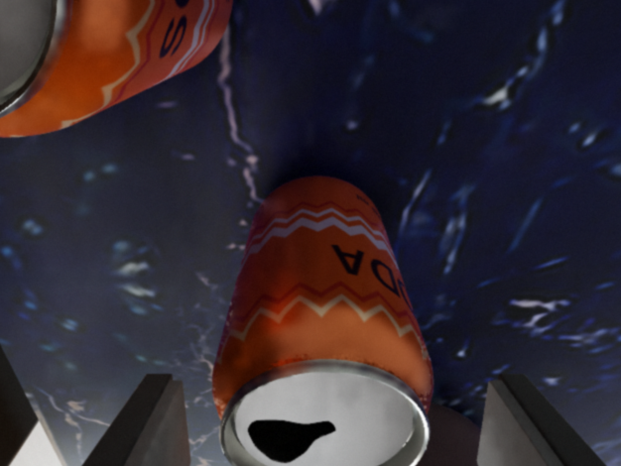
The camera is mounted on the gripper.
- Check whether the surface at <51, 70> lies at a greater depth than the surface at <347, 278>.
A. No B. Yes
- A
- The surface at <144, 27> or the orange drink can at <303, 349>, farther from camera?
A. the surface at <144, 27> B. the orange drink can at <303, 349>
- B
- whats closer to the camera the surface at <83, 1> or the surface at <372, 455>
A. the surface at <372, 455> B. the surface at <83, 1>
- B
